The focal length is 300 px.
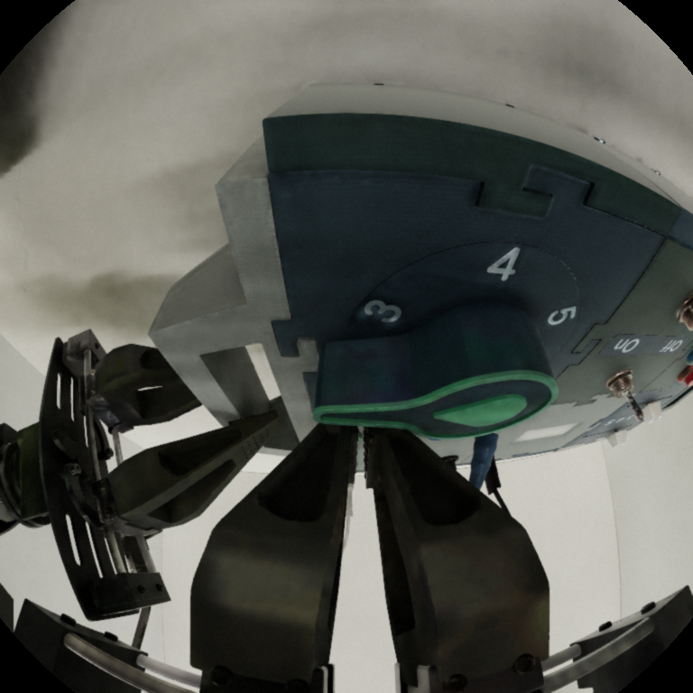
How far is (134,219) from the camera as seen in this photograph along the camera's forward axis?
0.412 ft

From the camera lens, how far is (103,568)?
3.07 inches

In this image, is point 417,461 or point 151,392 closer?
point 417,461

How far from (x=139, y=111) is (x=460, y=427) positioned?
0.577 feet

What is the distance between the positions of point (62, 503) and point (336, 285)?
14.3 centimetres

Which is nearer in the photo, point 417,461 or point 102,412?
point 417,461

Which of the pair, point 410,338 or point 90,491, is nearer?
point 410,338

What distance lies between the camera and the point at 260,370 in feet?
0.809

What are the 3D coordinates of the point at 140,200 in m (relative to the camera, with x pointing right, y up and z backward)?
(-0.105, 0.074, -0.117)

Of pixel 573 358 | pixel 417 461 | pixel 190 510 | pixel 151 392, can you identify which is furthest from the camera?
pixel 151 392

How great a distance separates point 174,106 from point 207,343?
10.4cm

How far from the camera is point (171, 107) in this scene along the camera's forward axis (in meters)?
0.084

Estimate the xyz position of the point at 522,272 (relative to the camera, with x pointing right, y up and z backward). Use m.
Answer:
(0.041, 0.017, -0.061)

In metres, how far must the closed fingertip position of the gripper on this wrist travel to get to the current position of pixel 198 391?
0.063

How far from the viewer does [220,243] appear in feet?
0.476

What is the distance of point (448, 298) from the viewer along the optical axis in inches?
2.71

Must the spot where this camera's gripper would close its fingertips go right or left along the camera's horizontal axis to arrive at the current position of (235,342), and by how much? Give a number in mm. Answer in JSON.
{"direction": "left", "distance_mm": 35}

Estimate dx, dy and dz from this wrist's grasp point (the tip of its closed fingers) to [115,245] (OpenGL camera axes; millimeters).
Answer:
(-142, 84, -40)

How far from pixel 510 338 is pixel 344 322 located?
40 millimetres

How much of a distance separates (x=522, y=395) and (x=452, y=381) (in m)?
0.023

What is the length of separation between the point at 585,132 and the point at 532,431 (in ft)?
0.571

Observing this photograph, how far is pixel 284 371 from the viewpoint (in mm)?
94

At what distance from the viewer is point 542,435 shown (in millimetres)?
173

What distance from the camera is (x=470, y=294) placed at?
6.8cm

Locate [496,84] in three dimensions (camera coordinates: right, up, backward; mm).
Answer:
(60, 105, -79)

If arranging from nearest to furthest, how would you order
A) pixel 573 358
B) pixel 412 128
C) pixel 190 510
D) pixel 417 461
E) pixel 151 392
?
pixel 412 128, pixel 417 461, pixel 573 358, pixel 190 510, pixel 151 392

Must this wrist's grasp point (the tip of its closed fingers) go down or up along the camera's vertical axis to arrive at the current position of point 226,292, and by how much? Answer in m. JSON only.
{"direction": "up", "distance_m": 0.039}
